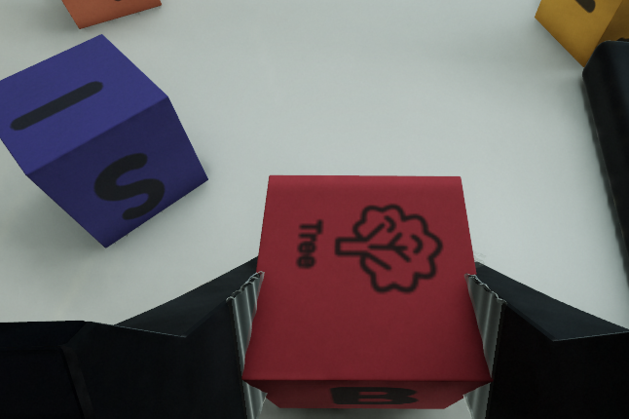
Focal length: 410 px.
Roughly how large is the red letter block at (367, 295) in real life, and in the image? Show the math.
True size ≈ 6.0 cm
Edges: (367, 175), (367, 408)
Size in pixels = 408 − 175 = 233 px
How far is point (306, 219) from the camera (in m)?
0.099
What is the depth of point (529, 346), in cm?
6.7
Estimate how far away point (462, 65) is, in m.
0.228
